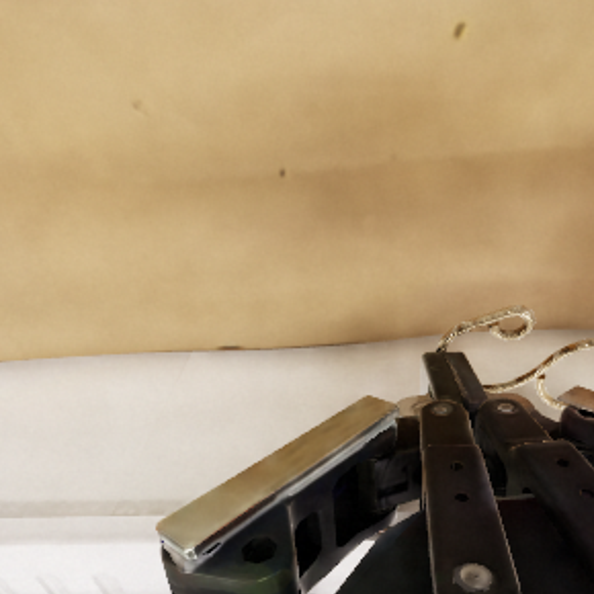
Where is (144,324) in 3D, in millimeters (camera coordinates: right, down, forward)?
(-64, 14, 229)

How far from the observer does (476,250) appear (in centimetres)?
19.6

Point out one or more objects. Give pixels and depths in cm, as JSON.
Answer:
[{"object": "metal wire hook", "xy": [568, 351], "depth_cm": 15.0}]

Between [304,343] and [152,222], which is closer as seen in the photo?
[152,222]

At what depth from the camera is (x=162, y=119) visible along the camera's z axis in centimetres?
17.5

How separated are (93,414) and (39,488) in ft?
0.12

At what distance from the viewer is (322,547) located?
101 mm

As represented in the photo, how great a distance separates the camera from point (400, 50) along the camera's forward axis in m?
0.15

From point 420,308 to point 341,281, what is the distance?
3.8 cm

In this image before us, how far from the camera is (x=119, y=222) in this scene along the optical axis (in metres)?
0.20

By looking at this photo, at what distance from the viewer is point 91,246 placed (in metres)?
0.21

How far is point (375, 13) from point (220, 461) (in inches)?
5.67

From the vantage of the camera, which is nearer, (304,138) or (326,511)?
(326,511)

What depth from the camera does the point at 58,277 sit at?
217mm

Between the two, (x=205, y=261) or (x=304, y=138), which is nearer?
(x=304, y=138)

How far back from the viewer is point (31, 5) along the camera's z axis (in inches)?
6.40

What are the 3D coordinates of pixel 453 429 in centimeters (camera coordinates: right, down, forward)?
(3.6, 3.0, 10.8)

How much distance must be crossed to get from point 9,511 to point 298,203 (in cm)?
14.0
